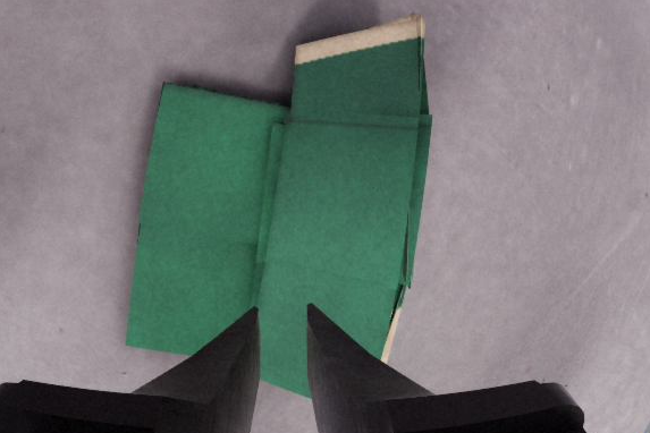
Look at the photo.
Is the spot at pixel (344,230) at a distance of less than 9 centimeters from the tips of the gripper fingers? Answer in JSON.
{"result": false}
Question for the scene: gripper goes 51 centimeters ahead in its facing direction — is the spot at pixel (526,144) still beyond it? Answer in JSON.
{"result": false}
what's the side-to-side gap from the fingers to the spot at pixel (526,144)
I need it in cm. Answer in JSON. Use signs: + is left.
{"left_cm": -20.4}
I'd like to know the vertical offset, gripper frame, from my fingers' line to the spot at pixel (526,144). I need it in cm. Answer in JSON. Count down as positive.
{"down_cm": -2.0}
